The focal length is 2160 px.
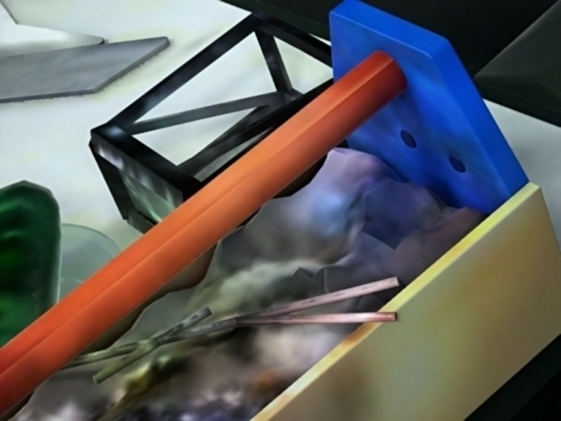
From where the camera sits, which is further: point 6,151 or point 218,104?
point 6,151

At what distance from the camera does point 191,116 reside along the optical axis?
0.98 meters

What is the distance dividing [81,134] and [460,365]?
12.02 inches

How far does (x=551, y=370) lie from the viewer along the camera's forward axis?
88.8 centimetres

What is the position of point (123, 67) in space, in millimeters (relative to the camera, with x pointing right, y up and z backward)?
(-79, 72, -1081)

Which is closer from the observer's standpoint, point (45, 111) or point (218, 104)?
point (218, 104)

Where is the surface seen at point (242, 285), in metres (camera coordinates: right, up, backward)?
(-0.015, -0.029, -0.835)

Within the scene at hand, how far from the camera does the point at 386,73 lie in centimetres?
81.2

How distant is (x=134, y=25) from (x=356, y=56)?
0.981 feet

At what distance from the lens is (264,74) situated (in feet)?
3.43

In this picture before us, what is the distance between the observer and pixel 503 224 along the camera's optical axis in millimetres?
806

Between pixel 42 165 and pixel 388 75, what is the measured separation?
28.3 centimetres

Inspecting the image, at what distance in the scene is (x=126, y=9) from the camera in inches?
44.43

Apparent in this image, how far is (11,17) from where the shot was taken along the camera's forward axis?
115.2 cm

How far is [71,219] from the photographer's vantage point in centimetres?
100.7

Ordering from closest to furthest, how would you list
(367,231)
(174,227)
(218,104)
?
(174,227)
(367,231)
(218,104)

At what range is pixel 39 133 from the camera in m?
1.07

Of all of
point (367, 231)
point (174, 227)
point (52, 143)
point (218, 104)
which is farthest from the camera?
point (52, 143)

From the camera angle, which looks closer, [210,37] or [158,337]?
[158,337]

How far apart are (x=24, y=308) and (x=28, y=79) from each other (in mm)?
243

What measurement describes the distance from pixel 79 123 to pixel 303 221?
23.5 cm

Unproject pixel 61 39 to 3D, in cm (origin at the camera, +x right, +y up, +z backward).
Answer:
(-11.4, 8.9, -112.0)

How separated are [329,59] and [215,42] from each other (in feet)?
0.21
